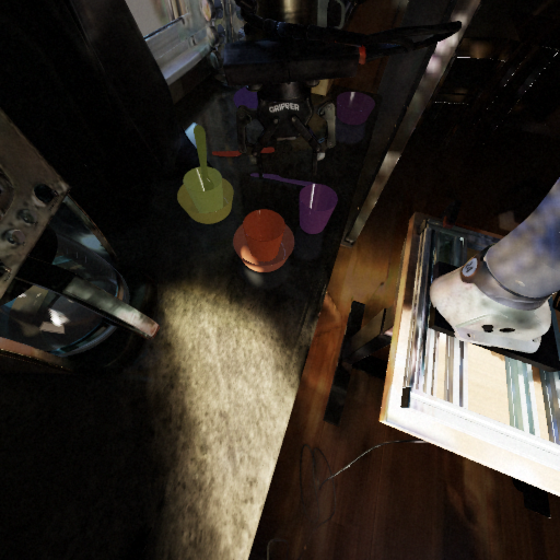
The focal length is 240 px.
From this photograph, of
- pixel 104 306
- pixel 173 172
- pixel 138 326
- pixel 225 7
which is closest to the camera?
pixel 104 306

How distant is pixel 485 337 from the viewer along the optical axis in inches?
19.15

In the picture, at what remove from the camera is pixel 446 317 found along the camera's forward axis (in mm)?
504

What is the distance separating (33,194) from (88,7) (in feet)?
1.337

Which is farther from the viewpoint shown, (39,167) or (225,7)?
(225,7)

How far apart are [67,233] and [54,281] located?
168 millimetres

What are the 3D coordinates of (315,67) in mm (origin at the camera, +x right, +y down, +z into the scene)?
(35, -211, 235)

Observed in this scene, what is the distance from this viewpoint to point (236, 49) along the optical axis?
0.240 meters

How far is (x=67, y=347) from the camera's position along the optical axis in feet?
1.042

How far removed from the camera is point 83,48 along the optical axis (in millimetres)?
403

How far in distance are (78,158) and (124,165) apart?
9.1 cm

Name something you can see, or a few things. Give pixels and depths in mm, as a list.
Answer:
- purple bowl [361,104]: 774 mm
- orange cup [263,243]: 414 mm
- green cup [209,198]: 481 mm
- purple cup [312,199]: 519 mm

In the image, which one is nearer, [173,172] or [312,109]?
[312,109]

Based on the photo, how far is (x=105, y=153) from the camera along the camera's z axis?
0.503 metres

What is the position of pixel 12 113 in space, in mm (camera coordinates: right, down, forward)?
(-417, -260, 370)

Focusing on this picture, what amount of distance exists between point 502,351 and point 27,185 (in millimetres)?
777

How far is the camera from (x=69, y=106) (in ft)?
1.431

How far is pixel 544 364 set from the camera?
470 millimetres
